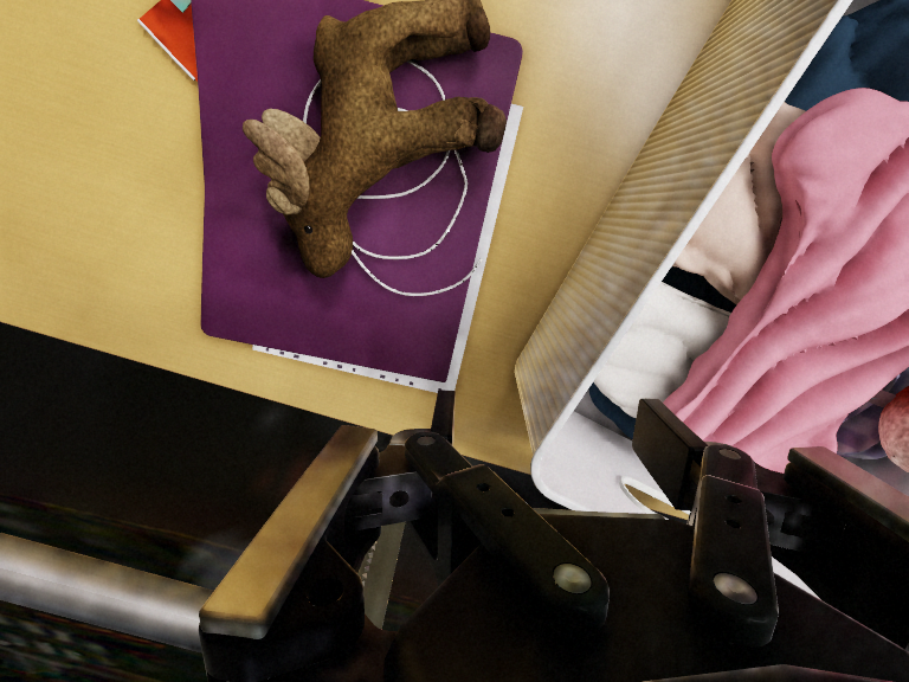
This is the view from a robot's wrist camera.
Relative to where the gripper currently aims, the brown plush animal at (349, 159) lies 11 centimeters left and 12 centimeters up.
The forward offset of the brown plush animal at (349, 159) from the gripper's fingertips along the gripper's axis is 16 centimeters.
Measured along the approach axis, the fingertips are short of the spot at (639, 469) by 17 centimeters.
